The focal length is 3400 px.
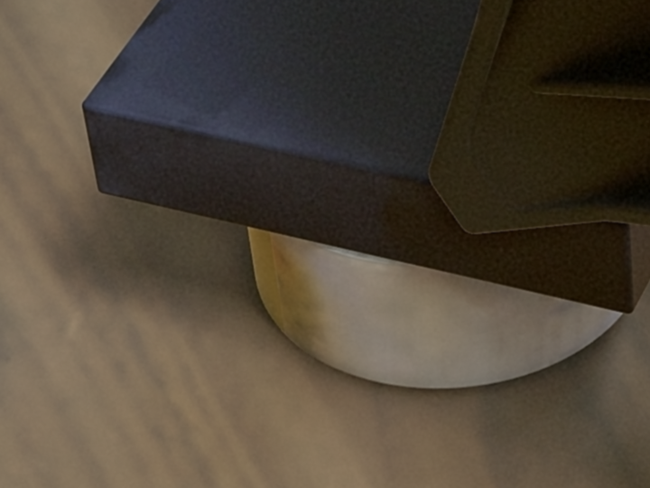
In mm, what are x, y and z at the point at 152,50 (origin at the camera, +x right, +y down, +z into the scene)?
(-28, -31, 544)

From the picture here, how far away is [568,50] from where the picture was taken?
0.467 metres

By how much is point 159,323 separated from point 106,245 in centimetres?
2.3

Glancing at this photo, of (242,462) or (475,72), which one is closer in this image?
(475,72)

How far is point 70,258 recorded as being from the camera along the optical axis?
58.0cm

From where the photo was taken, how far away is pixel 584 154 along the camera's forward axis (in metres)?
0.480

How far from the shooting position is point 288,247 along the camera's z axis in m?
0.542

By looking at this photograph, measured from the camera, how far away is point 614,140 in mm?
475

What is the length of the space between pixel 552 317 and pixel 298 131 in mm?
53

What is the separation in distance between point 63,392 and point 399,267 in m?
0.064

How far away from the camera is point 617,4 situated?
45.7 cm

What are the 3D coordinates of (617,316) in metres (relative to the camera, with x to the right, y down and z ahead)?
(0.048, 0.012, 0.555)

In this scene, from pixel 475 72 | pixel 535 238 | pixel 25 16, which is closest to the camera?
pixel 475 72

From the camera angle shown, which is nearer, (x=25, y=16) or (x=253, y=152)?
(x=253, y=152)

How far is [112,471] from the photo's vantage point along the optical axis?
541 mm

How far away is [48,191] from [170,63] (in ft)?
0.203

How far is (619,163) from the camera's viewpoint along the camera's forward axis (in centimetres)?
47.8

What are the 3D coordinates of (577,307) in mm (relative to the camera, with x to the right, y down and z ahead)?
(40, 10, 544)

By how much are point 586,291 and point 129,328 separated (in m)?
0.089

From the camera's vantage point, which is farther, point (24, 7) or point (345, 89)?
point (24, 7)

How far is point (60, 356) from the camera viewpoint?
56.3cm

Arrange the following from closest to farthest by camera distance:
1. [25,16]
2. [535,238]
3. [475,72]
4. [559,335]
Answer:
[475,72] < [535,238] < [559,335] < [25,16]

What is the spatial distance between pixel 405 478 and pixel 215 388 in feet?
0.127
